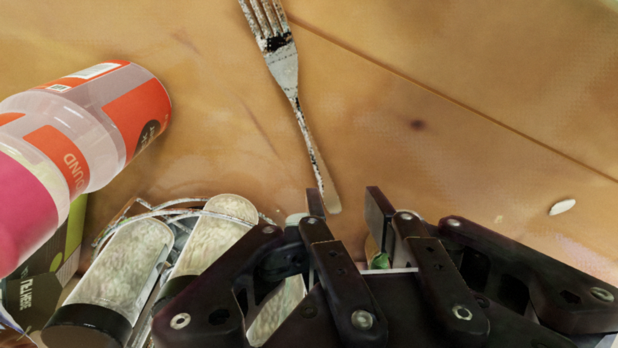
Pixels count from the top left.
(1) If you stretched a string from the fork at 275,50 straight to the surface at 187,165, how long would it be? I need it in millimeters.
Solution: They're about 112 millimeters apart.
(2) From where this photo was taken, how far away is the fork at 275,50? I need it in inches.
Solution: Roughly 7.1 inches from the viewpoint.
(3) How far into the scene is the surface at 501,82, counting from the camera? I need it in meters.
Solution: Approximately 0.191 meters.
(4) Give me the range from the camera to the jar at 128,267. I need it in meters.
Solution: The camera is 0.197 meters from the jar at 128,267.
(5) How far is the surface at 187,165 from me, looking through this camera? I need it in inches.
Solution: The depth is 9.0 inches.
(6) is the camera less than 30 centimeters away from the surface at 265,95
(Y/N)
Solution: Y
